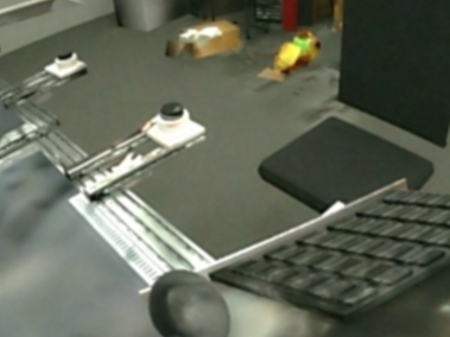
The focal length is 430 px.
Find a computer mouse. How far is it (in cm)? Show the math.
Location: (188, 304)
Edges: (157, 334), (219, 293)
Span in the image = √((219 − 157)² + (334 − 293)²) = 74 px
True span ≈ 5.6 cm
Distance = focal length × true span ÷ span in the image = 430 × 5.6 ÷ 74 = 32.5 cm
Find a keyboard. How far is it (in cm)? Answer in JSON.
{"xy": [369, 246], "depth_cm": 32.2}
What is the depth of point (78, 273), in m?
0.828
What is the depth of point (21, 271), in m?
0.847
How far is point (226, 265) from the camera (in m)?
0.387
